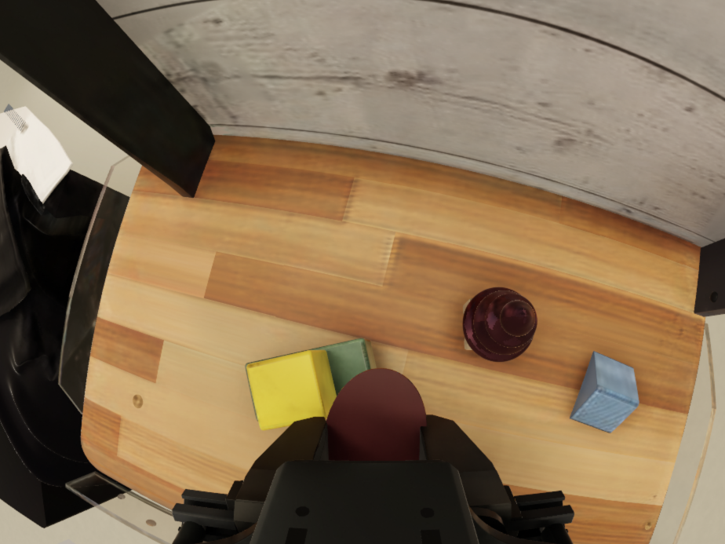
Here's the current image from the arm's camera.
**After a 12 millimetres push forward along its pointing axis, is the end effector still shy of the dark red tiered cone at (494, 337)?
a: Yes
b: No**
a

**Is the separation between the blue block at (609, 387) and the tool tip below 300 millimetres?
a: No
b: Yes**
b

**Using the camera on my hand, how far up or down is the dark red tiered cone at (494, 337) from where I point?
a: down by 28 millimetres
b: up by 28 millimetres**
b

**hmm, the dark red tiered cone at (494, 337)... left of my hand or right?
a: right
b: left**
a

